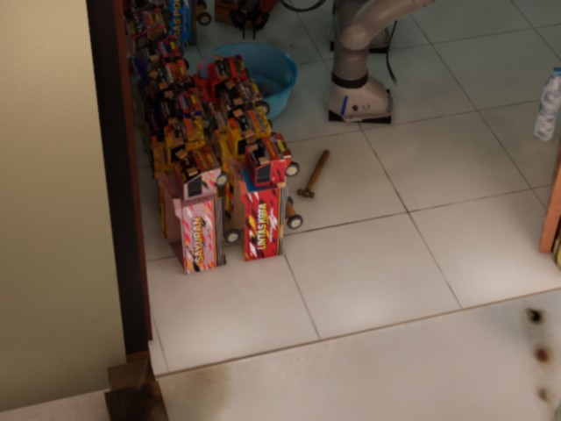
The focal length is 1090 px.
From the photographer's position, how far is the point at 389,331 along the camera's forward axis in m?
2.908

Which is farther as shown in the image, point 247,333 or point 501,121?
point 501,121

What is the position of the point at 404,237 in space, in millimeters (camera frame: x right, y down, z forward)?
(359, 77, 3160)

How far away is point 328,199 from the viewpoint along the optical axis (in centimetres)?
327.3

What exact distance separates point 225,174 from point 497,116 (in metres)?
1.126

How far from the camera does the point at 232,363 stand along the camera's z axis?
281.4cm

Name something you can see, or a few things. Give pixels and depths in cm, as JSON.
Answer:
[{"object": "red toy truck", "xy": [270, 203], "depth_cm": 294.9}, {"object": "plastic water bottle", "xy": [545, 131], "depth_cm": 346.7}, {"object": "wooden handled hammer", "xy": [325, 153], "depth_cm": 339.8}, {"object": "pink toy truck", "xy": [199, 217], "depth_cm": 290.3}]

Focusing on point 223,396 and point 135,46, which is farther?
point 135,46

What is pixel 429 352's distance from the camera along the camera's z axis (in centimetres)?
285.8

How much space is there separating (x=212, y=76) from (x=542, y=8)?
1.528 m

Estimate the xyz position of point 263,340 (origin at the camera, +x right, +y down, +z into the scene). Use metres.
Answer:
(-0.045, 0.341, 2.860)

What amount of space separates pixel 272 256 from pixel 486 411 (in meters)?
0.749

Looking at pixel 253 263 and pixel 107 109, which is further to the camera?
pixel 253 263

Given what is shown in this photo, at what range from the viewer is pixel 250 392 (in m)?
2.747

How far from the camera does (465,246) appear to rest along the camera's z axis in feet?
10.300

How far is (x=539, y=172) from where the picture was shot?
3388 millimetres

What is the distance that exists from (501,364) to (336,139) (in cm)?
98.4

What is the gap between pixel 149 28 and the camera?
10.865 feet
